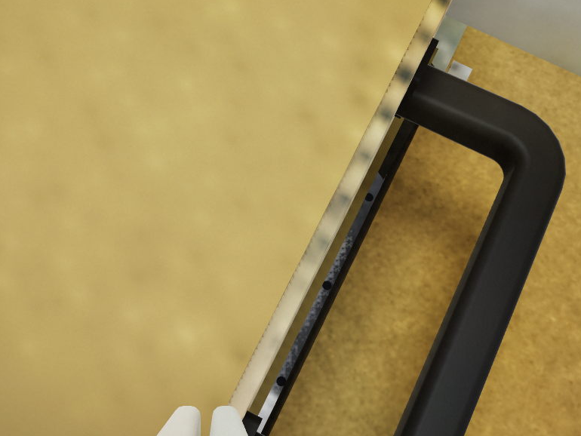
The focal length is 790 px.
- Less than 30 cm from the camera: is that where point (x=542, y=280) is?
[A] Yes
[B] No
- [B]
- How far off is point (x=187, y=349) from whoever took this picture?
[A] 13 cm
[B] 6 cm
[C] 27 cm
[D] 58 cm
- [C]
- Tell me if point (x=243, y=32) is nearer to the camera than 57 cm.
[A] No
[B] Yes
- [B]
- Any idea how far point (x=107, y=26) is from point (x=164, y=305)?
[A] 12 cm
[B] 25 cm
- [A]
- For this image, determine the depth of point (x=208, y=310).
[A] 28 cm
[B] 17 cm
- [A]
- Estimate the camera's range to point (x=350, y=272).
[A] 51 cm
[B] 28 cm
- [A]
